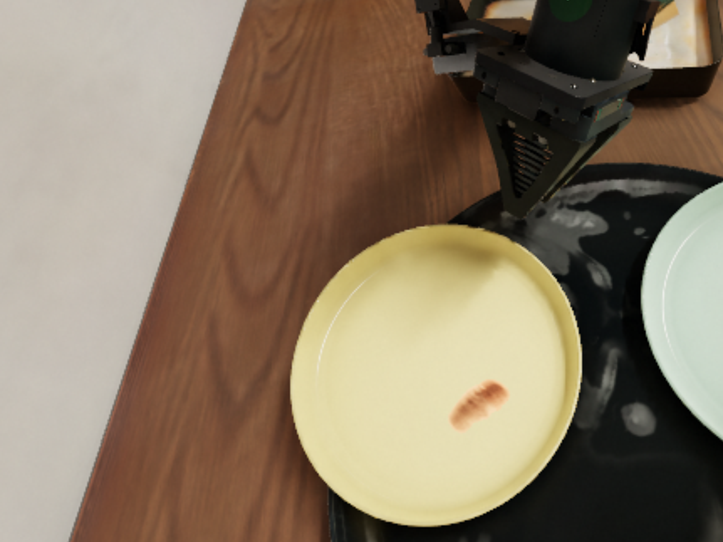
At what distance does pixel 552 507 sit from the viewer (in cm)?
29.9

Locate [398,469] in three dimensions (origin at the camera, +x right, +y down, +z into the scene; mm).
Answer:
(32, 109, 335)

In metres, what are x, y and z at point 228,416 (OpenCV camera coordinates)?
(-0.080, 0.092, 0.431)

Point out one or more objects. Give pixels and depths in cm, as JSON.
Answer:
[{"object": "yellow plate", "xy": [418, 440], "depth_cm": 33.8}]

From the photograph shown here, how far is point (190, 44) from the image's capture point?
66.3 centimetres

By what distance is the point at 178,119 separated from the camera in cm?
61.6

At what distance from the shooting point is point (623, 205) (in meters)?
0.357

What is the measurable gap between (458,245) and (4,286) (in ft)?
1.010

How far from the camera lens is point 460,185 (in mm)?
443

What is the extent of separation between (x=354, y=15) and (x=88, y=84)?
347 millimetres

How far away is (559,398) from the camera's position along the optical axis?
1.045ft

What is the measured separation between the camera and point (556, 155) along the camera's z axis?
241mm

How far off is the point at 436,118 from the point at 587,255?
230 millimetres

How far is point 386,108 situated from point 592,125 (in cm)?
35.0

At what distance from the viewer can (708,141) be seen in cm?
35.1
